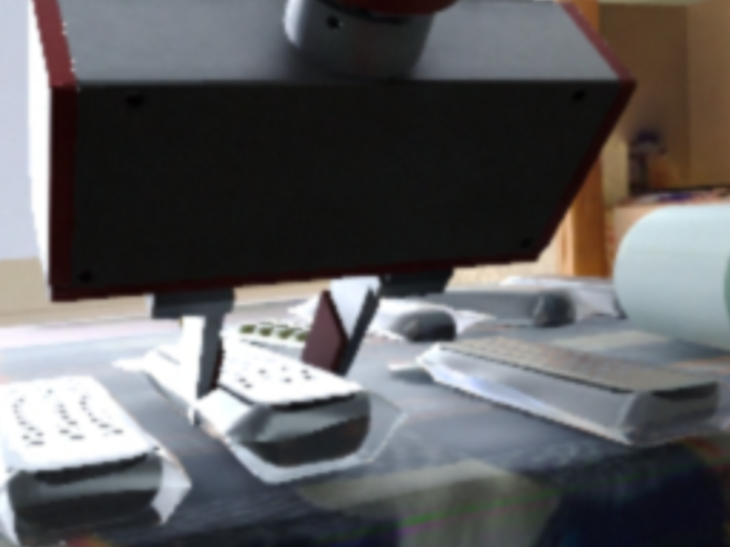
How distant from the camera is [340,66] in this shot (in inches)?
9.18

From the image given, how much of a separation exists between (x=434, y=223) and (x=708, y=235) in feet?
0.853

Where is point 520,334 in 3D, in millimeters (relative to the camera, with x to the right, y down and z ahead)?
(106, 42, 646)

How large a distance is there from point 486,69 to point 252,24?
63 mm

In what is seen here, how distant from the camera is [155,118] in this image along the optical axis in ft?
0.718

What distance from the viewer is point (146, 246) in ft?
0.818

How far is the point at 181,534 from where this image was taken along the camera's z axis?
27.2 cm

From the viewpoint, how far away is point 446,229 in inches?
11.29

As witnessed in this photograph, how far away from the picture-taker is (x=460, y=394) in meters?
0.455

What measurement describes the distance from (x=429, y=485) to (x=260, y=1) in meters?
0.161

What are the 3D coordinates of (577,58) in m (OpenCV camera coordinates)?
(0.060, -0.061, 0.268)

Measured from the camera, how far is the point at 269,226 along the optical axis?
0.260m

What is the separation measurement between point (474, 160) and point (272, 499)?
0.127m

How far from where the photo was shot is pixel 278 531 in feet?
0.913
